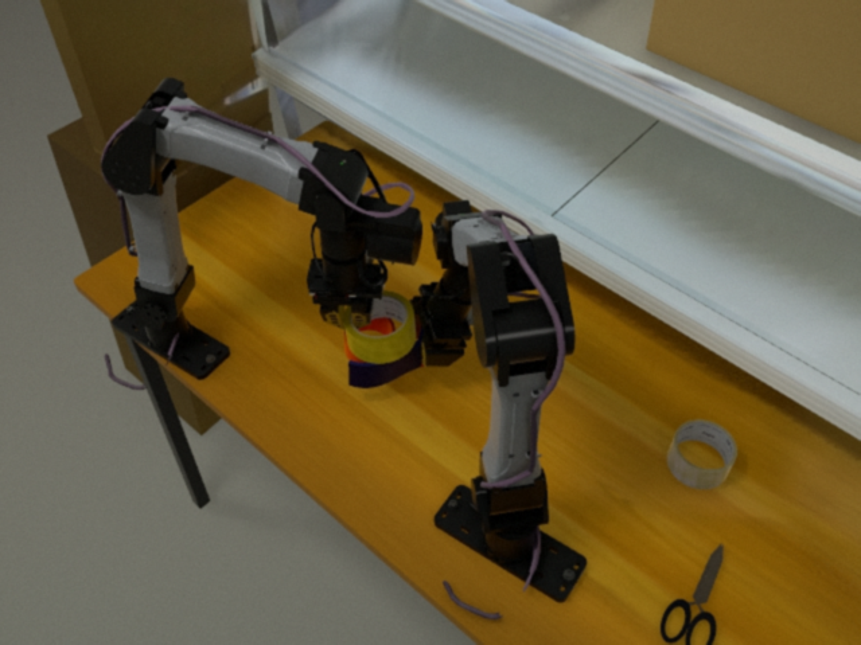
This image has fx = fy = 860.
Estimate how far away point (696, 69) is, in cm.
99.0
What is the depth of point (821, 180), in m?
0.899
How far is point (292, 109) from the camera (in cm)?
177.5
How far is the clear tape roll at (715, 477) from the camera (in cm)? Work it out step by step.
Real size ≈ 9.6 cm
Opposite edges: (686, 484), (716, 423)
Size in the image = √((716 − 686)² + (484 − 423)²) = 68 px
Depth = focal length × real size ÷ size in the image = 860 × 9.6 ÷ 68 = 121.4 cm
